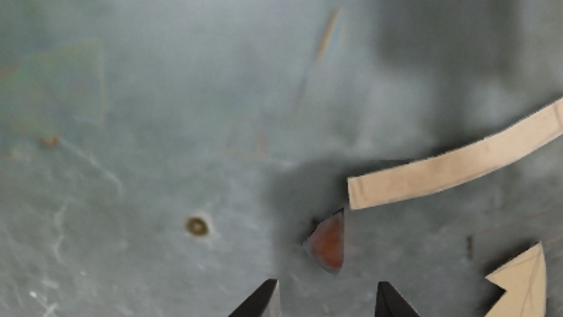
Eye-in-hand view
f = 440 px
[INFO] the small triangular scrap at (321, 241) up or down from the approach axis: Down
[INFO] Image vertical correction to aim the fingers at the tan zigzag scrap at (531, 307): Down
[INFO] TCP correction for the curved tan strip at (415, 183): 0.028 meters to the right, 0.013 meters up
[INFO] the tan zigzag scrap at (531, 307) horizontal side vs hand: Right
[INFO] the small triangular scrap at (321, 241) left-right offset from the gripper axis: 0.003 meters to the left
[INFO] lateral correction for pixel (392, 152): Right
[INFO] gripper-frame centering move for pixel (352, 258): 0.008 meters to the right, 0.021 meters down
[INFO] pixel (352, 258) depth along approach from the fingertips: 0.046 meters
